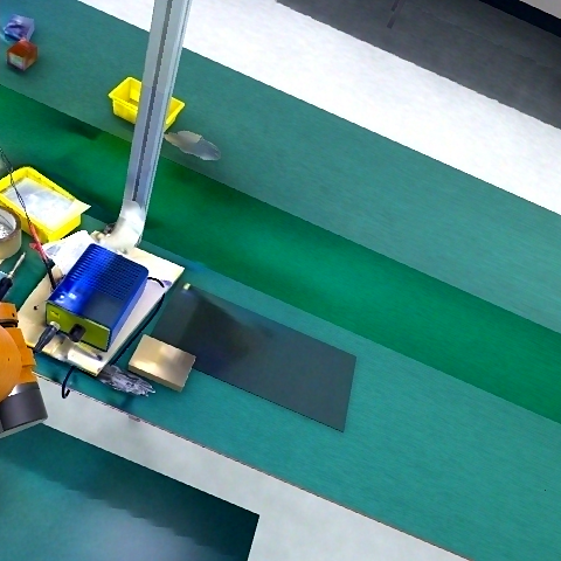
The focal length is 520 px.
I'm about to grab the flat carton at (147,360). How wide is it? 2.8 in.
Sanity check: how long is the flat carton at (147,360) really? 4.0 in.
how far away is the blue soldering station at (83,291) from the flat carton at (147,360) 6.4 in.
